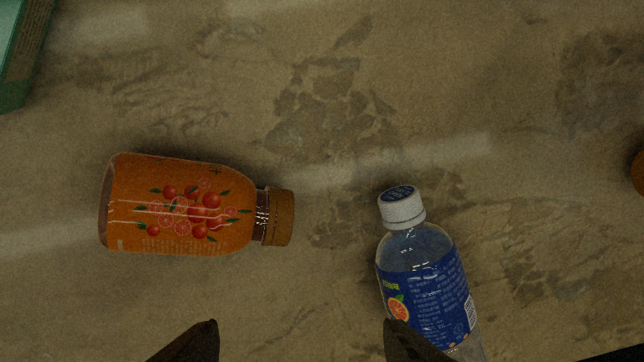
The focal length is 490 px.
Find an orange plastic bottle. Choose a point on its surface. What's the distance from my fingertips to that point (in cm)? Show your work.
Where the fingertips would meet: pixel (296, 316), depth ≈ 14.3 cm
Orange plastic bottle: pixel (166, 196), depth ≈ 28.9 cm
Ahead = object depth - fingertip depth = 28.9 - 14.3 = 14.6 cm
Right of the fingertips ≈ -8.5 cm
Down from the fingertips ≈ -3.1 cm
Distance = √(ahead² + right² + down²) = √(14.6² + (-8.5)² + (-3.1)²) = 17.2 cm
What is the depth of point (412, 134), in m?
0.36
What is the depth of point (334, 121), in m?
0.35
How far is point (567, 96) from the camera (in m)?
0.37
